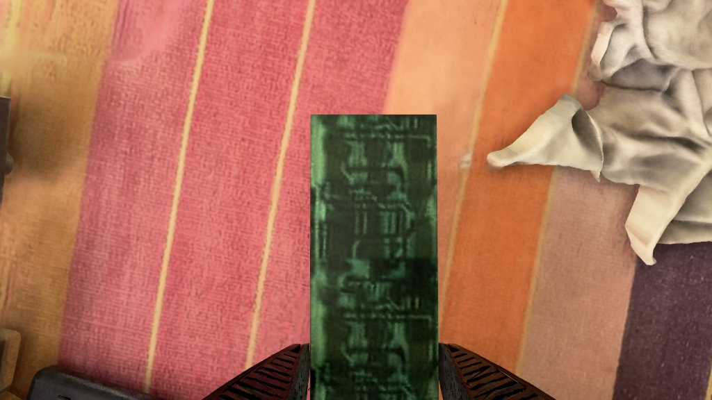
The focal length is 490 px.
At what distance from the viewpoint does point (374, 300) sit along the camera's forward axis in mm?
155

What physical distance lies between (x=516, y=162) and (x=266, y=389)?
0.457ft

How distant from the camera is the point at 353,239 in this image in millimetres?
156

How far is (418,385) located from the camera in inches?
6.07

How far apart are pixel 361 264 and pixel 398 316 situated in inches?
0.78

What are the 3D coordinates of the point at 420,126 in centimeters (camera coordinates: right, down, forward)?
(2.1, -2.4, 15.7)

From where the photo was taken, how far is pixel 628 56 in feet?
0.675

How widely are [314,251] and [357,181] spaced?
26mm

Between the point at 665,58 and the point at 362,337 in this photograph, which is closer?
the point at 362,337

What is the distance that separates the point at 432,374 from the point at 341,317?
0.034 metres

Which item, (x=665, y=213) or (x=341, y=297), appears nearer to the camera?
(x=341, y=297)

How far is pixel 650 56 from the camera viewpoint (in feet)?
0.658

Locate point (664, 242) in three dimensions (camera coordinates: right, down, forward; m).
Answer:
(0.130, 0.018, 0.207)

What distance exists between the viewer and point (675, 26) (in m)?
0.197

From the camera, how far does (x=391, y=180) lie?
0.157 metres

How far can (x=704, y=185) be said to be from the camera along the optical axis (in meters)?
0.203

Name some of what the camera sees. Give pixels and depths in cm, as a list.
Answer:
- green circuit board [364,181]: 15.7 cm

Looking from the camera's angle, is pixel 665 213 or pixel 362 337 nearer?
pixel 362 337
